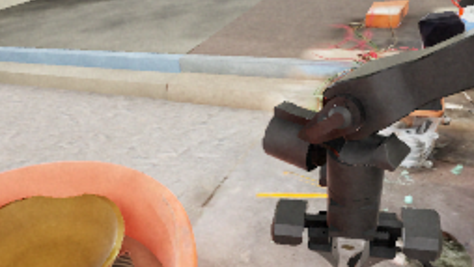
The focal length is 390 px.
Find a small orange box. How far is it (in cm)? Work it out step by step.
Position in the image: (394, 8)
Edges: (366, 15), (406, 12)
Size in pixels = sqrt((406 - 366)^2 + (15 - 12)^2) = 40 px
Real size: about 11.3 cm
Distance from the camera = focal length * real size / size in pixels = 390 * 11.3 / 40 = 110.2 cm
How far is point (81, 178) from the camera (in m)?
0.574
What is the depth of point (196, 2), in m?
1.687
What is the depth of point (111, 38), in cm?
136.8
